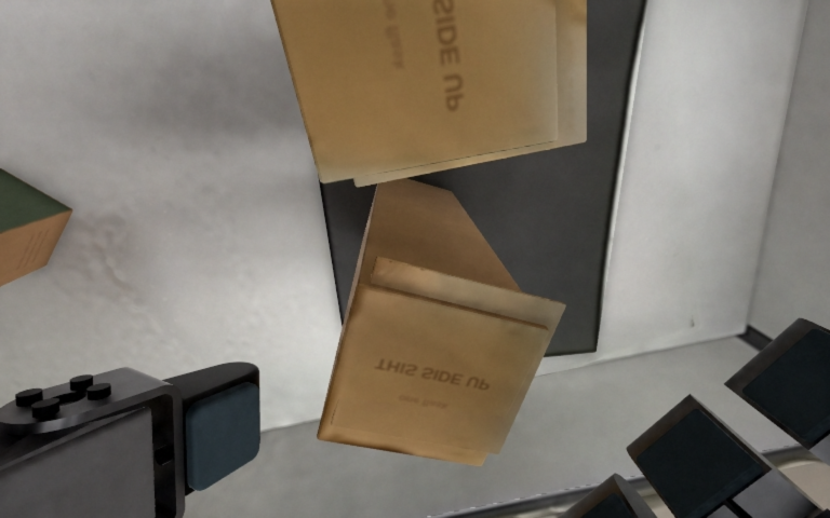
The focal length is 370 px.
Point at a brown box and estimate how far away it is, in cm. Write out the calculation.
Position in the image: (459, 363)
Endpoints: (347, 305), (545, 351)
Span in pixels = √((545 - 347)² + (351 - 305)²) = 203 px
True span ≈ 6.5 cm
Depth = focal length · true span / span in pixels = 370 · 6.5 / 203 = 11.8 cm
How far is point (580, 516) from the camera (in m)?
0.108
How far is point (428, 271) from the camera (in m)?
0.111
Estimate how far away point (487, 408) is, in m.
0.128
